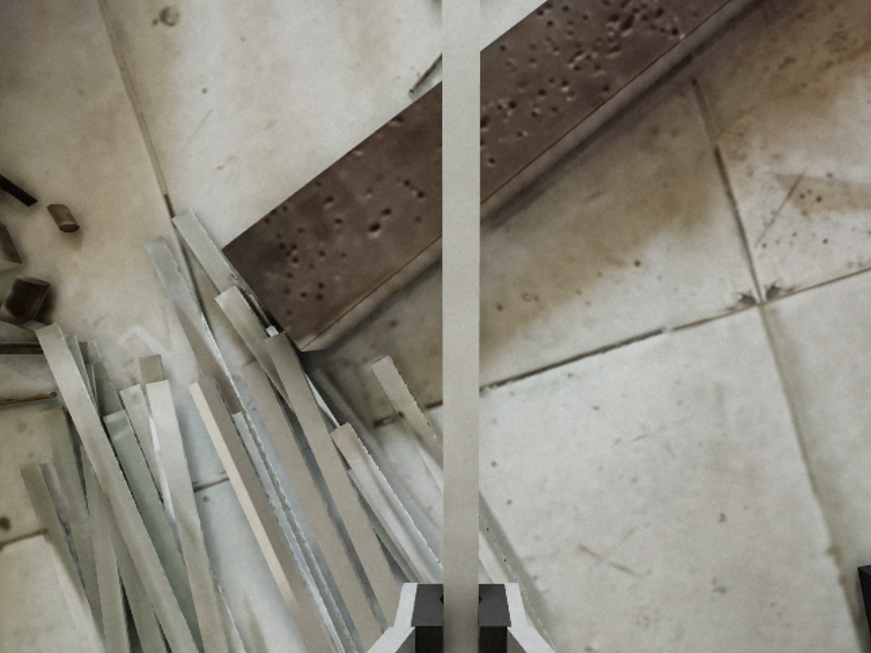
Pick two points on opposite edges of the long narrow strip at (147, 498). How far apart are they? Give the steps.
Physical span ≈ 13.2 cm
Endpoints: (114, 413), (202, 639)
Span in pixels = √((202 − 114)² + (639 − 413)²) = 243 px
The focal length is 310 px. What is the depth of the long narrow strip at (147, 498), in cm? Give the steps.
Distance from the camera = focal length × physical span ÷ span in pixels = 310 × 13.2 ÷ 243 = 16.8 cm
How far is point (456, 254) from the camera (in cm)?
9.5
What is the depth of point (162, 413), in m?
0.164
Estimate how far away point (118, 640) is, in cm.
16.7
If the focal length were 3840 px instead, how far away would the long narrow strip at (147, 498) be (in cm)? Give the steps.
Distance from the camera = focal length × physical span ÷ span in pixels = 3840 × 13.2 ÷ 243 = 208.6 cm
